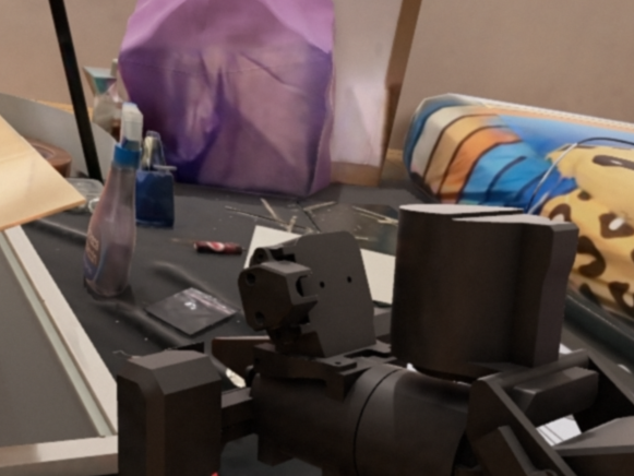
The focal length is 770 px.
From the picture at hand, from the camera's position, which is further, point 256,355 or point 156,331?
point 156,331

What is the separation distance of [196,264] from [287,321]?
67.9 cm

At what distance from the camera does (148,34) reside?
1.190m

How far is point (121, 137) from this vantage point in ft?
2.684

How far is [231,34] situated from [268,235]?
33.0cm

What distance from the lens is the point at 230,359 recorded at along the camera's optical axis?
461 mm

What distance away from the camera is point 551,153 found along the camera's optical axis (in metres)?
1.309

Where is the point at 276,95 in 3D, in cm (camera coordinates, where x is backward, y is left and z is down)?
(-130.0, 7.2, -23.4)

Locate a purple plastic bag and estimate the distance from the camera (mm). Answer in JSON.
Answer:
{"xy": [244, 49], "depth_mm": 1255}

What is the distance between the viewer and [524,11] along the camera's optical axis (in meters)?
2.101

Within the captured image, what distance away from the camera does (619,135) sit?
1.520 m

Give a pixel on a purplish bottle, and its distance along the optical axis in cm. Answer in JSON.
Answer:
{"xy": [100, 260], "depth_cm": 82.3}

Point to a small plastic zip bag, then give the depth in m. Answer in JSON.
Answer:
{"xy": [191, 306], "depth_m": 0.864}

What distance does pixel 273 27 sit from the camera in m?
1.271

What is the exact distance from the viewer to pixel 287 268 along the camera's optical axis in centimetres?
33.7

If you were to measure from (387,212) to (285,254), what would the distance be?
3.730 ft

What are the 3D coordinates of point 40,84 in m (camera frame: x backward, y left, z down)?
(-1.658, 0.613, -0.340)

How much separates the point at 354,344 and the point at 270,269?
6.1 cm
